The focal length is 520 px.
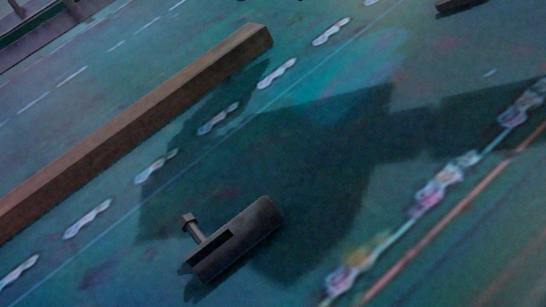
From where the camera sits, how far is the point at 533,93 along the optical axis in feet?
1.108

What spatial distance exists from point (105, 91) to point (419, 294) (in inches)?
22.70

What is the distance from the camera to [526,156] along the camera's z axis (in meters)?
0.300

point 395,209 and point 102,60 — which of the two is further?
point 102,60

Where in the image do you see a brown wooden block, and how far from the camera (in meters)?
(100,145), 0.524 meters

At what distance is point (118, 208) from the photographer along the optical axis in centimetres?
45.9

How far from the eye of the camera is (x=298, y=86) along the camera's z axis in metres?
0.486

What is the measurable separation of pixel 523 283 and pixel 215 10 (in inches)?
25.53

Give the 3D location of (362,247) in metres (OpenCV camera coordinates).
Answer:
(0.051, 0.054, 0.301)

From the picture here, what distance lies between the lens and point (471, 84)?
1.227ft

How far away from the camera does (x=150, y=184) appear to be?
467 millimetres

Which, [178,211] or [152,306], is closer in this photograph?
[152,306]

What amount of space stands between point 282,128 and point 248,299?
172mm

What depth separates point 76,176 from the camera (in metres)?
0.521

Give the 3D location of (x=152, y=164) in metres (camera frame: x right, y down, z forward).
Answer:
(-0.114, 0.010, 0.495)

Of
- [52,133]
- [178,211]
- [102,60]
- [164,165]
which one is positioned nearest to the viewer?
[178,211]

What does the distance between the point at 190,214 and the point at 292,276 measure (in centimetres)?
8.7

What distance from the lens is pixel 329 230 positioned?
32.4 cm
